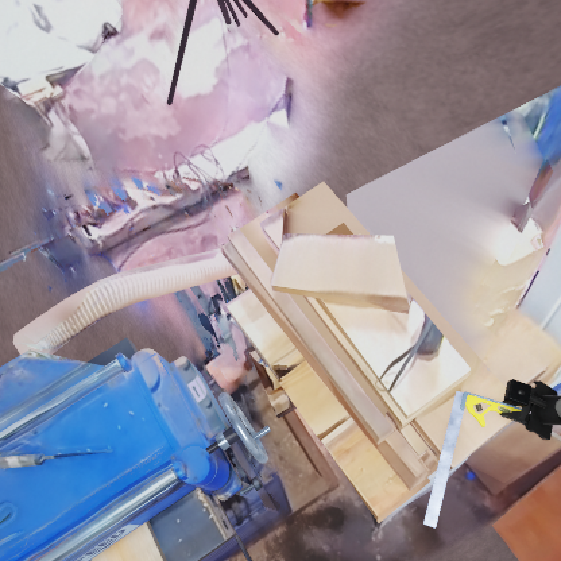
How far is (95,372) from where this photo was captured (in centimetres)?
139.0

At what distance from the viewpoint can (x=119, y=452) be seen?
1.326 meters

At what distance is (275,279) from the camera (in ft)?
3.933

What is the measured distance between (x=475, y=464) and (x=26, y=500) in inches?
62.31

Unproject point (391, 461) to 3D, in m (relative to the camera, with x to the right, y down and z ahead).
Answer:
(0.247, 0.402, 1.148)

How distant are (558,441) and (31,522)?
1.535 meters

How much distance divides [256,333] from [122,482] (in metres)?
0.480

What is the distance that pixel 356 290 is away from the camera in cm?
115.6

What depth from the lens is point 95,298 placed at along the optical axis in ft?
5.272

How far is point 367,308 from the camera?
3.842 feet

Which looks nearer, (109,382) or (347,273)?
(347,273)

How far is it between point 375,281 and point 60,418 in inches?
34.62

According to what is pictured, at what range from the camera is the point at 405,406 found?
106.1 centimetres

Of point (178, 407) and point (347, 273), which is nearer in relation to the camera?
point (347, 273)

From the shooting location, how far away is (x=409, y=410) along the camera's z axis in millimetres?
1056

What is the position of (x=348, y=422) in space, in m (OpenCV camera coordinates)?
(0.161, 0.337, 1.235)

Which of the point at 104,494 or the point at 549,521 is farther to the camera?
the point at 549,521
